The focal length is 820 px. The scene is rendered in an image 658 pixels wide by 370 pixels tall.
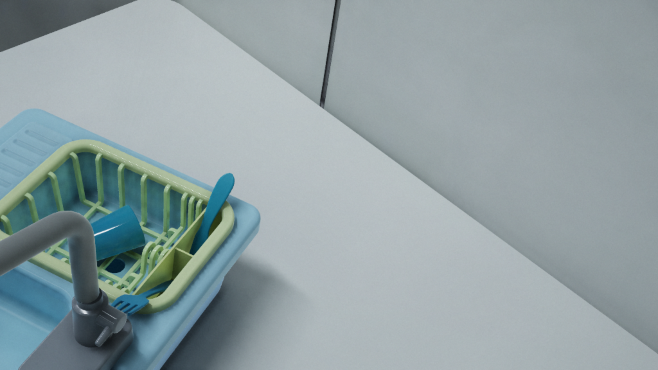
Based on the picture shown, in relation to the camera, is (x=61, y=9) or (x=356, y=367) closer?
(x=356, y=367)

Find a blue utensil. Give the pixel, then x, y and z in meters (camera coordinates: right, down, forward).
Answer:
[212, 211], at (-0.103, 0.023, 0.724)

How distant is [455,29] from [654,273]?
30.3 centimetres

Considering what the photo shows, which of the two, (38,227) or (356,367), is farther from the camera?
(356,367)

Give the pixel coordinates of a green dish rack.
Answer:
(220,229)

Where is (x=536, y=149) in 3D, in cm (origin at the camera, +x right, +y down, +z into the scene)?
(20.6, -3.5, 80.9)

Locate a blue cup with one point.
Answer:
[115,241]

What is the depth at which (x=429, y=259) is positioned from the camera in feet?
2.827

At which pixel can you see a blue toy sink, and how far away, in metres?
[164, 329], 0.641 metres

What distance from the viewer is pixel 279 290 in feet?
2.644

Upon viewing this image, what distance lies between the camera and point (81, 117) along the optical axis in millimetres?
942

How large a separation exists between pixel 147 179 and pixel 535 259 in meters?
0.417

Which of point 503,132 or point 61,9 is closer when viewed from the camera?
point 503,132

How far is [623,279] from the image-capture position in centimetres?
80.6

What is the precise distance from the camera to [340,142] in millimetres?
974

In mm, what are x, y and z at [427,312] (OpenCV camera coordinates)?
(98, 127, 811)

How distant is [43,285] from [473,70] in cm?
45.3

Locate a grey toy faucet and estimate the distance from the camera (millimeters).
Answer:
[100,334], 577 millimeters

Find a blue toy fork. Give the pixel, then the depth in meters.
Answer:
(132,301), 0.636 meters

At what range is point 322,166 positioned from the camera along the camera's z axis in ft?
3.083

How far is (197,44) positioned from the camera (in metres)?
1.072

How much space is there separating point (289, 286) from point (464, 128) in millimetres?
250

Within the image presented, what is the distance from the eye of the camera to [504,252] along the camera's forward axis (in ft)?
2.899
